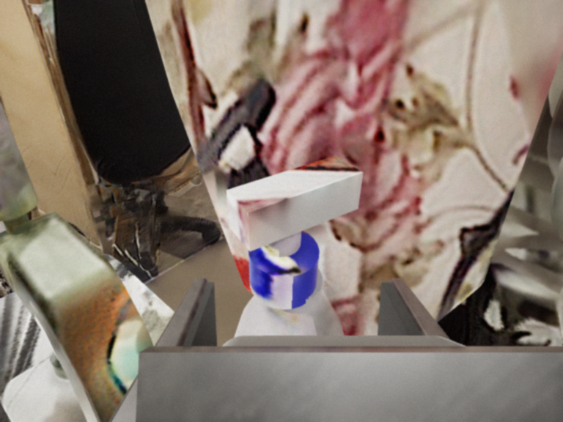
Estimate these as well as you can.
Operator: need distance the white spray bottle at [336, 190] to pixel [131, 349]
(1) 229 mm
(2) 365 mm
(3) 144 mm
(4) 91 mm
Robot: (3)
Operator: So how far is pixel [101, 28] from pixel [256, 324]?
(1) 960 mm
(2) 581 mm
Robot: (1)
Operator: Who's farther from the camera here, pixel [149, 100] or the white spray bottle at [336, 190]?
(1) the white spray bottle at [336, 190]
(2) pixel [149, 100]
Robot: (2)
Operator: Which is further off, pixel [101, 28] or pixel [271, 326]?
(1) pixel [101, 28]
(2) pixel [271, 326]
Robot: (1)
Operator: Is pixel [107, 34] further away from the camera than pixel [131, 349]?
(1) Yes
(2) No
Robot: (1)
